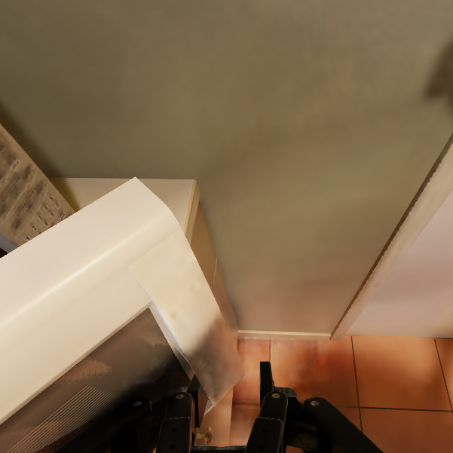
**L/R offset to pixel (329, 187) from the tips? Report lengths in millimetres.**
134 mm right

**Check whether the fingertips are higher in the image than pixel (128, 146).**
no

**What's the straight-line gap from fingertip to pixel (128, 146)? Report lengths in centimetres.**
~42.2 cm

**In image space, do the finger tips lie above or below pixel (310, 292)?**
below

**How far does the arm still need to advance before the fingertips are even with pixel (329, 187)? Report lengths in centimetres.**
~35.9 cm

